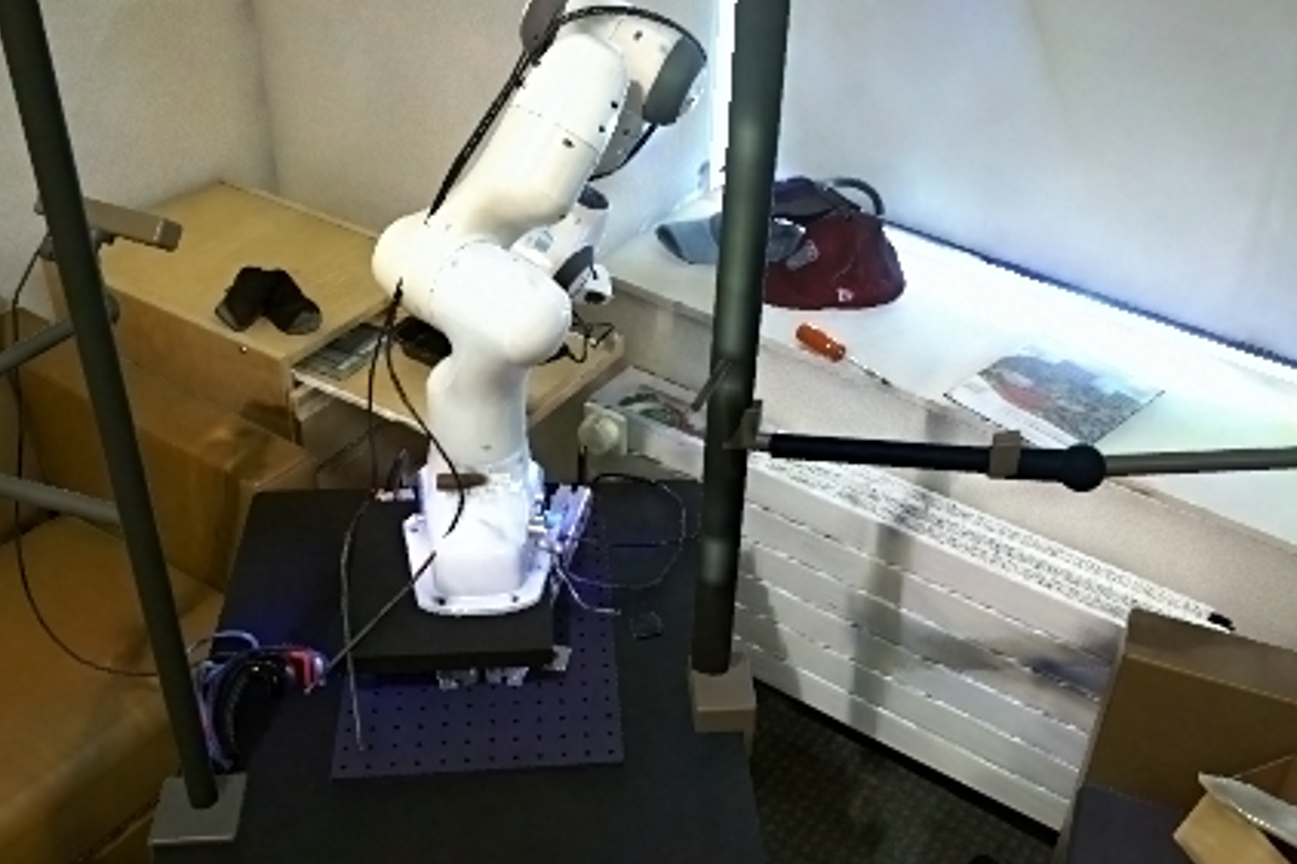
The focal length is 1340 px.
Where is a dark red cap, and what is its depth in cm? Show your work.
Position in the image: (825, 247)
Edge pixels: (778, 261), (900, 261)
Span in pixels = 900 - 778 = 122 px
True span: about 20.5 cm
Depth = focal length * true span / span in pixels = 1340 * 20.5 / 122 = 225.2 cm
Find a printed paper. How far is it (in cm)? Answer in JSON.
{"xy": [1089, 395], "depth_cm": 202.7}
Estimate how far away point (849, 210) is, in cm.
228.1
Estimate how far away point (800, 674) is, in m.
2.27
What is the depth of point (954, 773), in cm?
216.9
